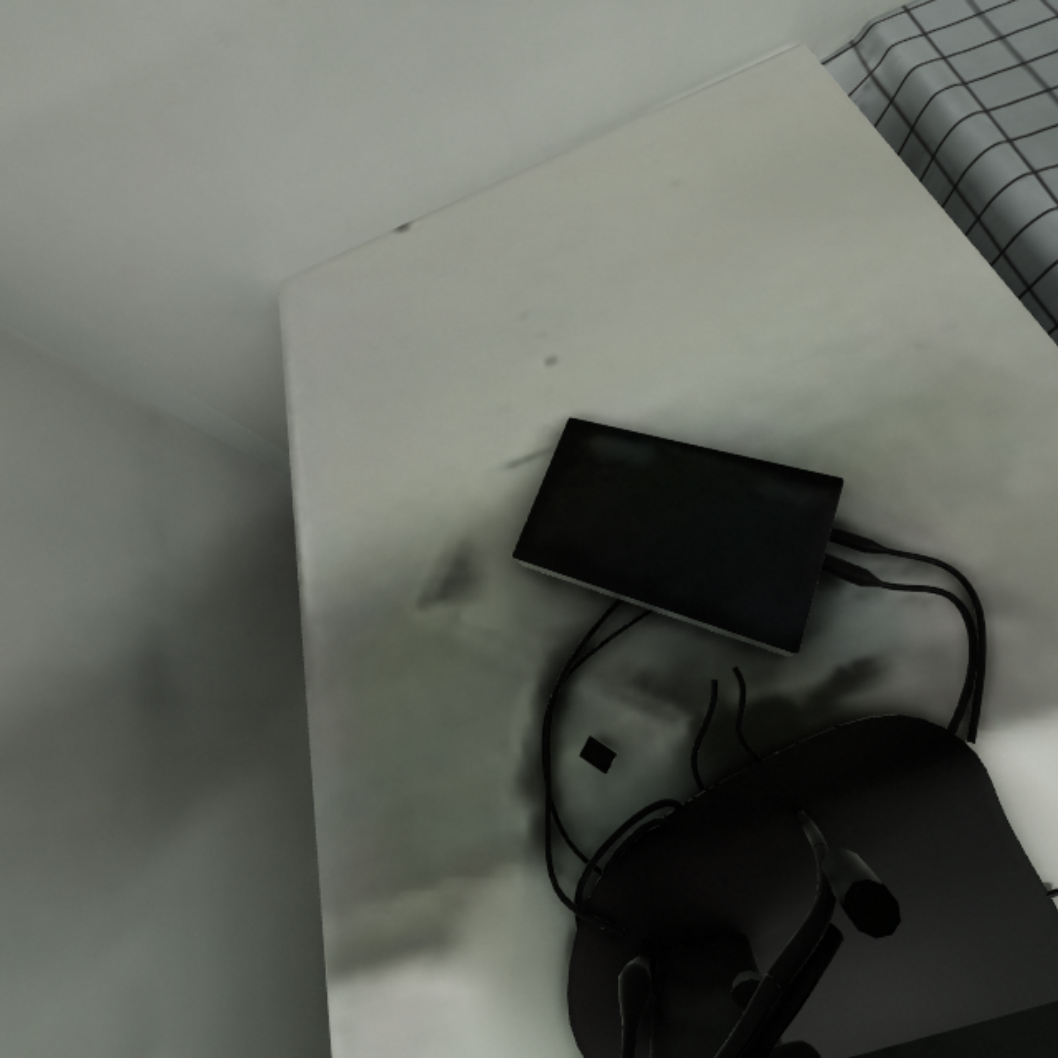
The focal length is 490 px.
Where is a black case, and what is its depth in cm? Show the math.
Location: (624, 513)
Endpoints: (537, 494), (821, 568)
Size in pixels = sqrt((821 - 537)**2 + (568 - 494)**2) = 293 px
Actual size ~ 18.8 cm
Distance = focal length * actual size / size in pixels = 490 * 18.8 / 293 = 31.4 cm
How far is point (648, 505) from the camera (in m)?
0.331
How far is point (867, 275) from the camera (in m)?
0.381
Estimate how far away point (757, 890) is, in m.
0.264
